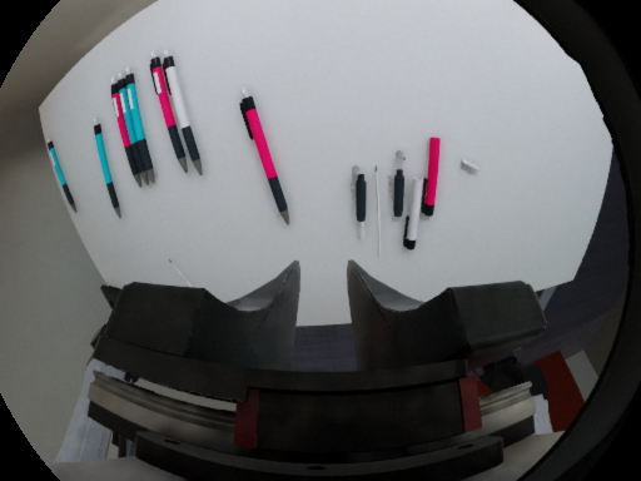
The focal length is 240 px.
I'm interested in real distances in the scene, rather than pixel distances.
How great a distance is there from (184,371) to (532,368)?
1.390ft

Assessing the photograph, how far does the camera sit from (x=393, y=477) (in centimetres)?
1.7

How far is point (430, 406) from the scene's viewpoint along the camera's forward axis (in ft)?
0.076

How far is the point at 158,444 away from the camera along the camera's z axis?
0.70 inches

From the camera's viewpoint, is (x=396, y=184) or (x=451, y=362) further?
(x=396, y=184)

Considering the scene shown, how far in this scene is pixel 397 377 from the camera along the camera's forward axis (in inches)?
0.98

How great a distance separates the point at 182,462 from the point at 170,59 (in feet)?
0.900

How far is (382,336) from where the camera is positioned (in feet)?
0.224

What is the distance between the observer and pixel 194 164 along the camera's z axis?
214 millimetres

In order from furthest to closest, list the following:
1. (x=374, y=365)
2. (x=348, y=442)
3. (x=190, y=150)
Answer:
(x=190, y=150) > (x=374, y=365) > (x=348, y=442)

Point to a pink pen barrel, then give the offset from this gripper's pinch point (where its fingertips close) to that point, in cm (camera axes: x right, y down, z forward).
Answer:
[431, 194], offset (10.6, -5.5, 7.6)

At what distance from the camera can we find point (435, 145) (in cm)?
19.3

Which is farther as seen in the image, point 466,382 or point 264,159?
point 264,159

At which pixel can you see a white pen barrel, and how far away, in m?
[415, 218], 0.233 m

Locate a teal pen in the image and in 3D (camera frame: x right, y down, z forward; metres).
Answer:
[118,209], at (-0.271, -0.041, 0.247)

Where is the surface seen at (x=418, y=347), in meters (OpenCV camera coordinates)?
(0.019, 0.021, 0.042)

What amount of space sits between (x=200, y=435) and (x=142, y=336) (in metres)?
0.017

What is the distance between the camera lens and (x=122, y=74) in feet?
0.521

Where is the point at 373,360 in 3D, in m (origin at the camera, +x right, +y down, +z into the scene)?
(0.019, 0.042, 0.078)

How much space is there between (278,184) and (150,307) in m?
0.204
